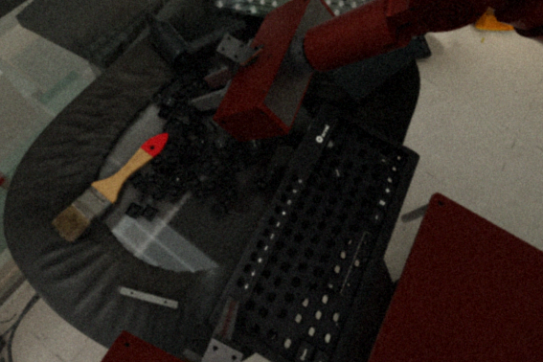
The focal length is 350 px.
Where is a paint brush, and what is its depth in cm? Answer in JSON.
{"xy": [65, 223], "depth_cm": 42.1}
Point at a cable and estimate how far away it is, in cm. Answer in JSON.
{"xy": [29, 306], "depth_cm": 77.6}
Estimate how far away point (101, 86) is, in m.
0.51
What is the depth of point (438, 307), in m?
0.61
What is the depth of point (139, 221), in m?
0.45
